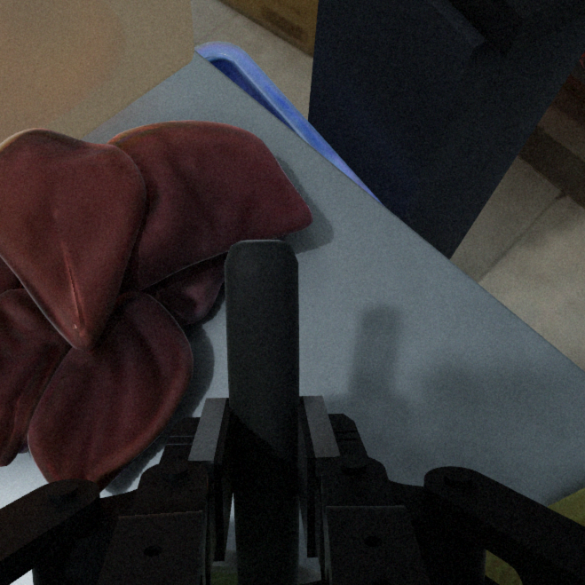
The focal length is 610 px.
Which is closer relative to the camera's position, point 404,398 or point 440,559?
point 440,559

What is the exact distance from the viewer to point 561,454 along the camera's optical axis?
25.0cm

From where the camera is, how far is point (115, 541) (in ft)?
0.275

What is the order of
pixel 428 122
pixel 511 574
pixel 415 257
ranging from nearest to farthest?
pixel 511 574
pixel 415 257
pixel 428 122

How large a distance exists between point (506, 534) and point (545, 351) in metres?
0.191

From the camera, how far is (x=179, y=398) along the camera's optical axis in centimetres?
23.6

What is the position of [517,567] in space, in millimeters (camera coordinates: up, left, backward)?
(-42, -34, -91)

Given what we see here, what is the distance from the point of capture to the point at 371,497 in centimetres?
10.3

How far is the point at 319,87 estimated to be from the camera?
0.519 m

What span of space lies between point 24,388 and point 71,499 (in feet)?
0.448

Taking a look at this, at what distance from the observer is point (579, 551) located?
0.088 meters

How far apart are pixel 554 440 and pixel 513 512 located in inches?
6.78

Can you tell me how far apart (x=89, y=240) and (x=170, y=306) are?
45mm

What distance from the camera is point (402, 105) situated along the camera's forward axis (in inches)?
16.64

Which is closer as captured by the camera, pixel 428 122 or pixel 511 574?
pixel 511 574

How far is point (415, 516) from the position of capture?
106mm

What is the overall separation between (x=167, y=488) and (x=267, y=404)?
40mm

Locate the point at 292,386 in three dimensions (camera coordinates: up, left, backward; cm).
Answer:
(-2.2, 0.0, -14.3)

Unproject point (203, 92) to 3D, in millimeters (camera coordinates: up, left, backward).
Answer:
(102, 45, -312)

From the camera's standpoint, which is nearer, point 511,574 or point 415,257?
point 511,574

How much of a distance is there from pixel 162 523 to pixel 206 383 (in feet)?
0.556

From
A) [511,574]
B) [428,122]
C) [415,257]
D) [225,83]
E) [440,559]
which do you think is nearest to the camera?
[440,559]

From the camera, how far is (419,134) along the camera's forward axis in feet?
1.390
